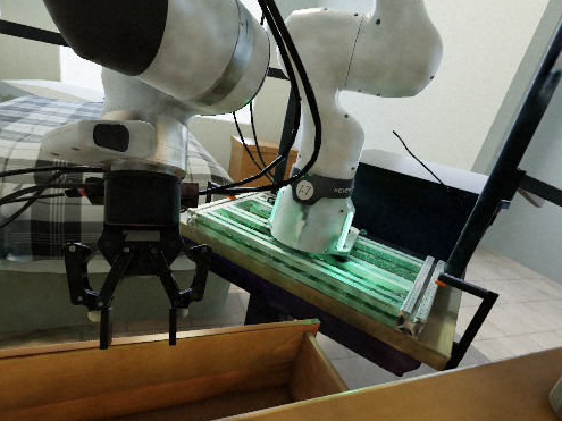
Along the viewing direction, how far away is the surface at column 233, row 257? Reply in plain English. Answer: The depth of the surface at column 233, row 257 is 0.653 m.
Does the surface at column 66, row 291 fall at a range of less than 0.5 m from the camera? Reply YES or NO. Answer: NO
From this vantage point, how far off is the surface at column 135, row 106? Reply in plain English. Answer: The distance from the camera to the surface at column 135, row 106 comes out to 0.289 m.
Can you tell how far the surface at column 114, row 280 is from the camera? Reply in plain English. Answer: The surface at column 114, row 280 sits 0.289 m from the camera.
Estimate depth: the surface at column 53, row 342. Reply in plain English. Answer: The range from the camera to the surface at column 53, row 342 is 1.193 m.
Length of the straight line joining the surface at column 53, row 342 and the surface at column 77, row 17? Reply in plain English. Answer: Measured point to point, the surface at column 53, row 342 and the surface at column 77, row 17 are 1.444 m apart.
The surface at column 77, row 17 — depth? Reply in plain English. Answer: Looking through the camera, the surface at column 77, row 17 is about 0.188 m away.
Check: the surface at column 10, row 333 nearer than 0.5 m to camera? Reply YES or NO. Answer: NO
